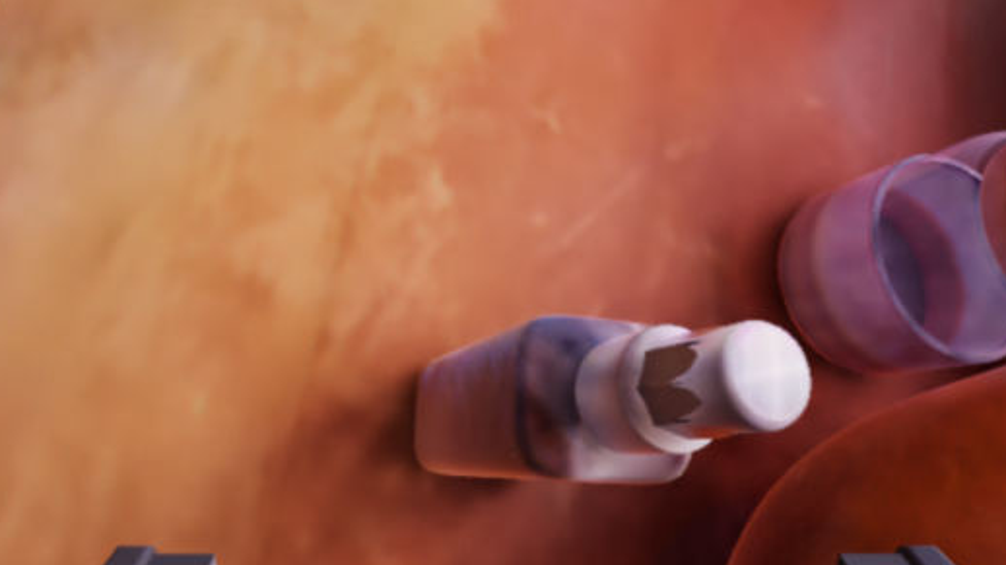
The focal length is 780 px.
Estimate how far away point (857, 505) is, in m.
0.169
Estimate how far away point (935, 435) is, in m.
0.166
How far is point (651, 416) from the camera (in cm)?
14.2
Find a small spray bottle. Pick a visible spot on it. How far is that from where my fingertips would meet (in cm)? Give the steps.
Where the fingertips would meet: at (516, 555), depth ~ 11.1 cm
Small spray bottle: at (461, 393), depth ~ 20.1 cm
Forward = object depth - fingertip depth = 20.1 - 11.1 = 9.0 cm
Right of the fingertips ~ -0.8 cm
Down from the fingertips ~ -0.6 cm
Straight-line distance = sqrt(forward**2 + right**2 + down**2) = sqrt(9.0**2 + (-0.8)**2 + (-0.6)**2) = 9.1 cm
